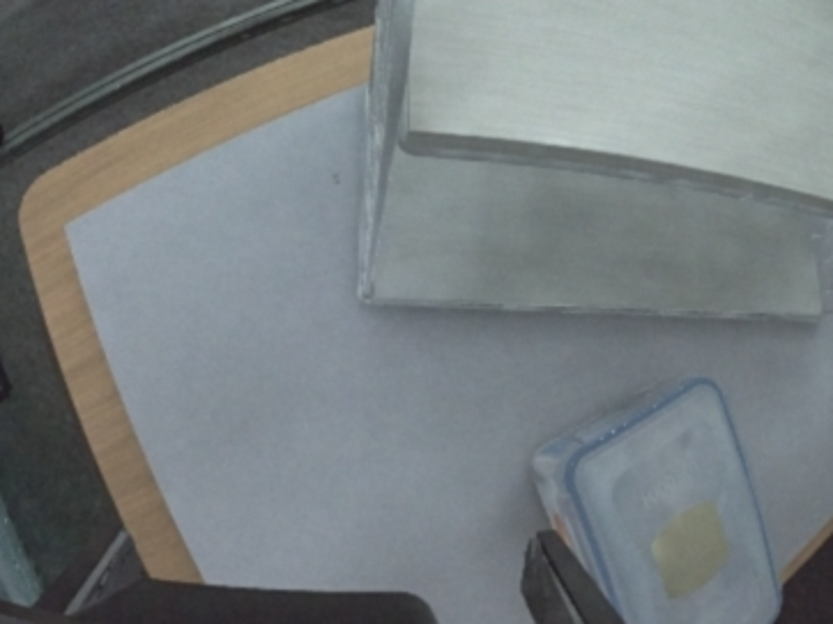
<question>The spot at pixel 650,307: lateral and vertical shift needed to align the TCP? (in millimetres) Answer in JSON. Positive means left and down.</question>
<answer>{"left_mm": -208, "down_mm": -18}</answer>
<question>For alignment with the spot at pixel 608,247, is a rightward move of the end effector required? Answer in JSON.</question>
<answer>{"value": true}</answer>
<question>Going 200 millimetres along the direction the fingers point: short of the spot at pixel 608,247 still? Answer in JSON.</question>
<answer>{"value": true}</answer>
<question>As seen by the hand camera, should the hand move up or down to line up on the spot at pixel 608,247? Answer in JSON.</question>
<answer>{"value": "up"}</answer>
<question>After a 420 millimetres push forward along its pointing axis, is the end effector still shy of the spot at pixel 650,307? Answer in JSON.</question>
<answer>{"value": false}</answer>
